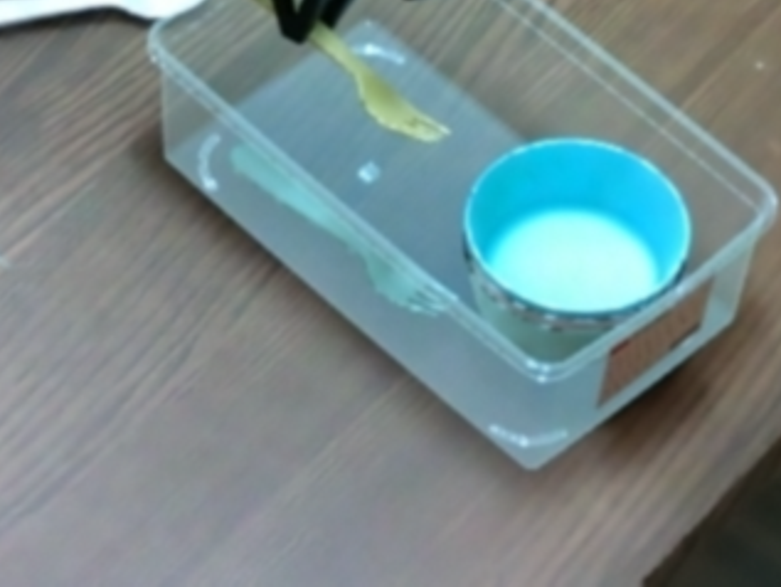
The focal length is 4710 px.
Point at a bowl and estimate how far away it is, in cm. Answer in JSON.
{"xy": [558, 210], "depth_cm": 253.7}
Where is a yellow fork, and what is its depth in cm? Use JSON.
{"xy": [388, 107], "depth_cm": 245.3}
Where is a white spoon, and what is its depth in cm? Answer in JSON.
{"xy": [161, 1], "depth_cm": 265.0}
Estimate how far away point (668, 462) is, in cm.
246.1
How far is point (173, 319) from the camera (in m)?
2.500
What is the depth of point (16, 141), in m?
2.576
